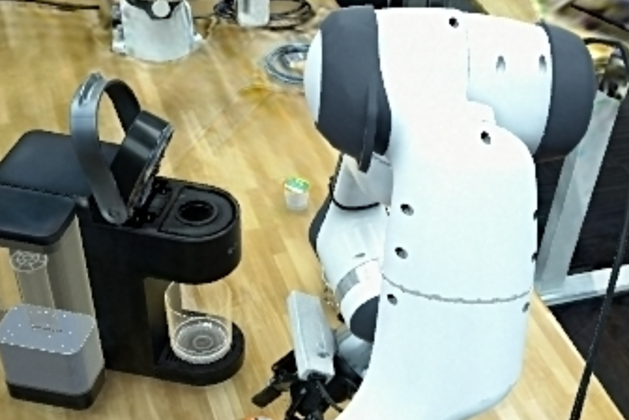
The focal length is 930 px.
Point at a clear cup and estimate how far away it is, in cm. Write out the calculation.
Pixel: (191, 336)
Edge pixels: (168, 324), (232, 320)
Size in pixels = √((232 - 168)² + (324 - 320)²) = 64 px
Actual size ≈ 8.6 cm
Depth = focal length · actual size / size in pixels = 930 · 8.6 / 64 = 125.0 cm
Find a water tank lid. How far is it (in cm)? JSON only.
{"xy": [23, 224], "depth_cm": 107.5}
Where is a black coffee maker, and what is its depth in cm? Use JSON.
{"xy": [139, 227], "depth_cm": 115.5}
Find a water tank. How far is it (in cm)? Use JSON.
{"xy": [12, 285], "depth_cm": 112.5}
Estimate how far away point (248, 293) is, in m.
1.484
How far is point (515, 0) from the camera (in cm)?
215.5
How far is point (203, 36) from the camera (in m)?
2.040
